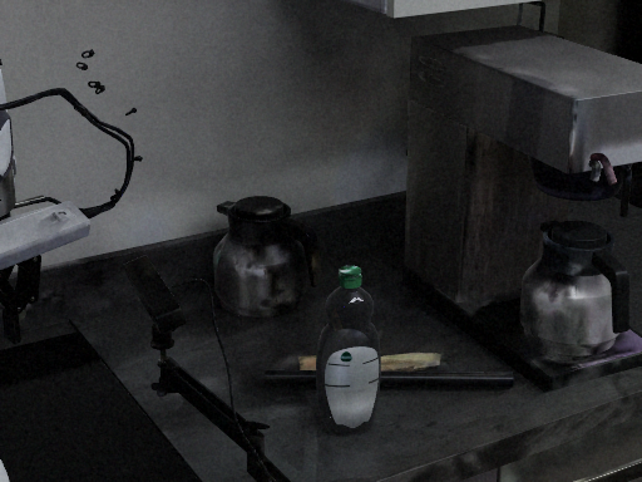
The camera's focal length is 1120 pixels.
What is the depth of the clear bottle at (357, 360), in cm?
149.9
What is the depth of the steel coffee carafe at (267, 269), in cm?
186.4
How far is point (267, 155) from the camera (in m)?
1.972
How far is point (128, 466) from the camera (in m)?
1.464
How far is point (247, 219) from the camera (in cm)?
181.9
